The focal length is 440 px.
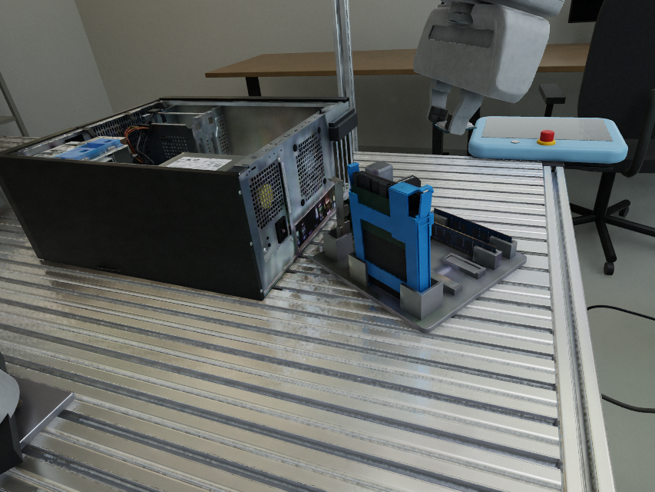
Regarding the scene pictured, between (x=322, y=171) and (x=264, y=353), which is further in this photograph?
(x=322, y=171)

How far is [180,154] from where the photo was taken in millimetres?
619

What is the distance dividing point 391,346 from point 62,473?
32.4 centimetres

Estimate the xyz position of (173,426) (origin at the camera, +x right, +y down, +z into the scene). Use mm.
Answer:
(-145, 171, 423)

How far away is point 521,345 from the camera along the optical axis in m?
0.46

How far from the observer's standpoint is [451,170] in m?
0.89

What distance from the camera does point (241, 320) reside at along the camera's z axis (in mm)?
545

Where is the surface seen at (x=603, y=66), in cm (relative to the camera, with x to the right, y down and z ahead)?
(95.8, -62.3, 148.1)

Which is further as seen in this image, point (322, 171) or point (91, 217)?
point (322, 171)

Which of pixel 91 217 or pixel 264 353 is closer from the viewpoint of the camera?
pixel 264 353

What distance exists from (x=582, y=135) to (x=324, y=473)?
868 mm

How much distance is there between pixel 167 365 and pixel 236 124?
0.54 m

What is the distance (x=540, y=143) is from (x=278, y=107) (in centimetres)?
53.1

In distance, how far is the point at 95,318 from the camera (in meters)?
0.58

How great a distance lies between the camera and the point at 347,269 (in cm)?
60.2

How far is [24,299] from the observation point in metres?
0.63

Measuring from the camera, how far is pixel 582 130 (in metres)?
0.93
